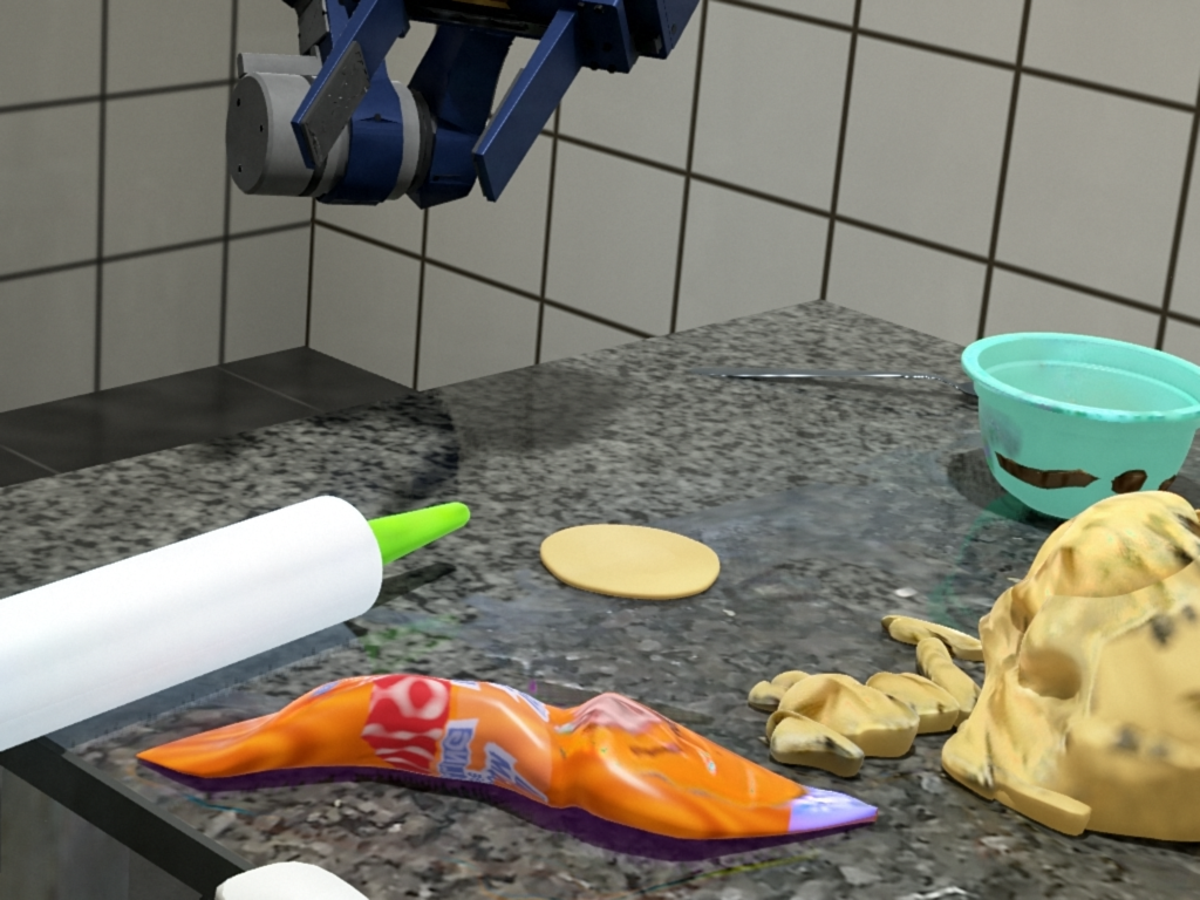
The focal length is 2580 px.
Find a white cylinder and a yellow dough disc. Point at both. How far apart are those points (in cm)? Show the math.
White cylinder: pixel (260, 588), depth ≈ 92.3 cm
Yellow dough disc: pixel (652, 574), depth ≈ 105.2 cm
Offset in the image plane ≈ 14.3 cm
Depth offset = 105.2 - 92.3 = 12.9 cm
Distance = sqrt(offset in the image plane^2 + depth offset^2) = sqrt(14.3^2 + 12.9^2) = 19.3 cm
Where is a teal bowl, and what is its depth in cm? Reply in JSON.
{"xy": [1149, 424], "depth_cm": 112.4}
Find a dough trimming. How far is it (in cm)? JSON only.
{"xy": [826, 752], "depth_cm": 90.3}
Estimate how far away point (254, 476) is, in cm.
112.7
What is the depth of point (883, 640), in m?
1.02
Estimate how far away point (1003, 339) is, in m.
1.21
